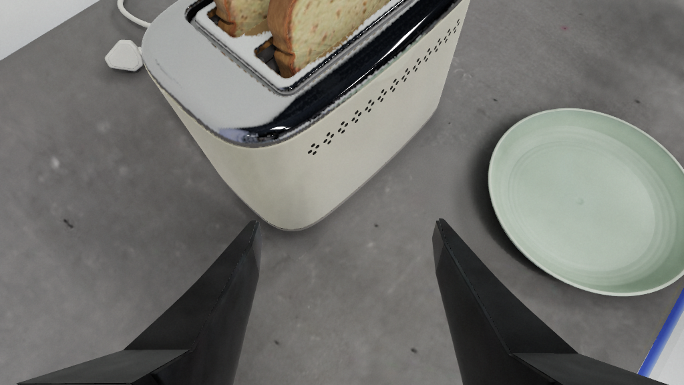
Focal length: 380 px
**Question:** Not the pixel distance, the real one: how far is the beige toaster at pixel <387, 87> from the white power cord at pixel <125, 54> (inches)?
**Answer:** 14.4 in

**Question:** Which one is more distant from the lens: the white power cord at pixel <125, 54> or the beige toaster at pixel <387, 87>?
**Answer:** The white power cord

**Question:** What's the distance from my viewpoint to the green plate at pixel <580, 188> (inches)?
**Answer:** 15.5 in

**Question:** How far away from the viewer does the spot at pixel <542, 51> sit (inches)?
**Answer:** 19.0 in

